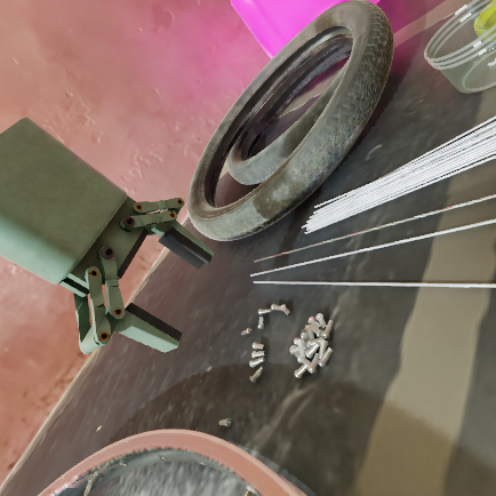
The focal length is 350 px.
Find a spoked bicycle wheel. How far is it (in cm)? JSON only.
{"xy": [76, 477], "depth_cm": 31.8}
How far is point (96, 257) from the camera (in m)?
0.266
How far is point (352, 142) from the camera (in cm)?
39.5
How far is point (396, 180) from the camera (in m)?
0.307
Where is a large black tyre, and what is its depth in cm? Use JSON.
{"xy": [358, 15], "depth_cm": 46.3}
